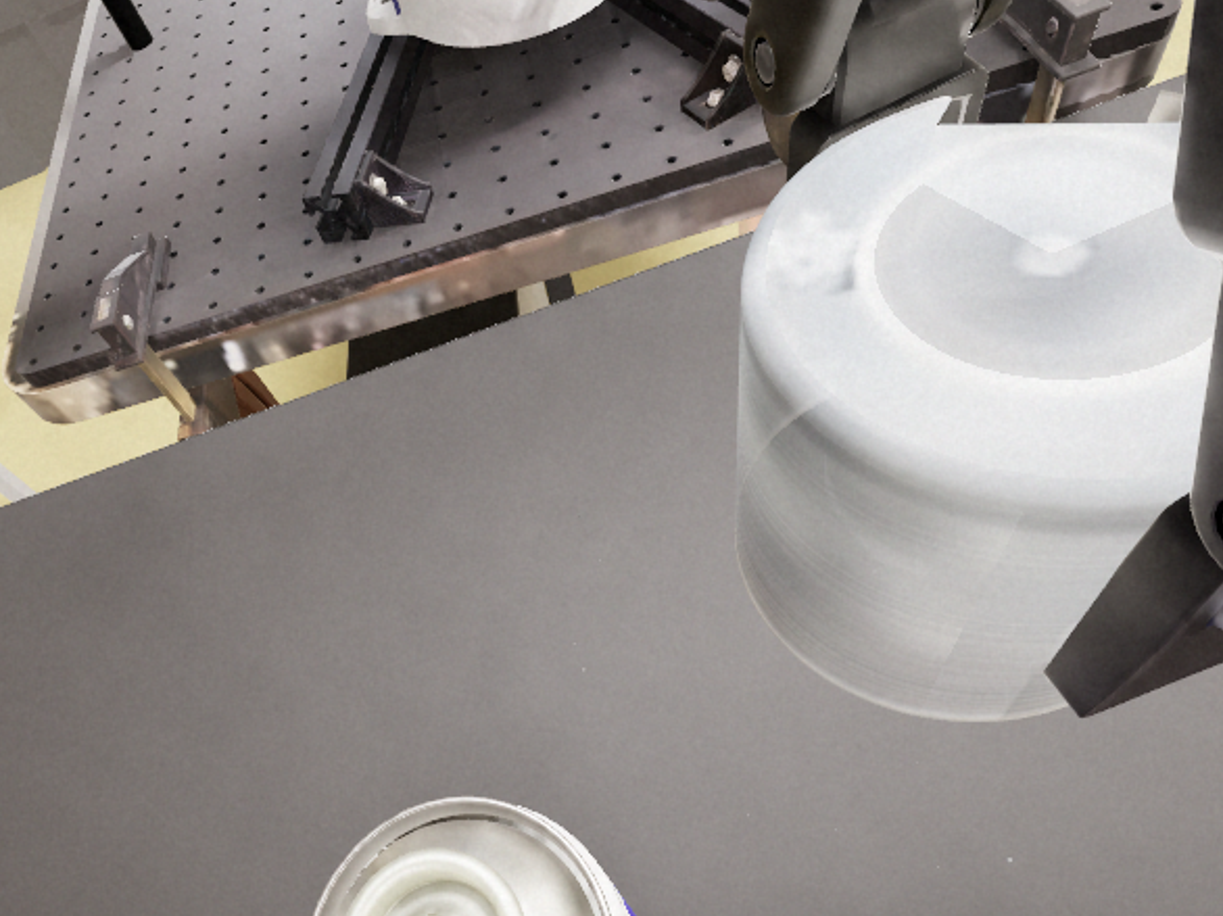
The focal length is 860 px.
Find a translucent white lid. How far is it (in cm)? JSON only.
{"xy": [965, 512], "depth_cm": 7.7}
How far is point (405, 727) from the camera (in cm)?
36.3
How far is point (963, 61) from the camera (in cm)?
9.9
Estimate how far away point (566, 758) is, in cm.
33.8
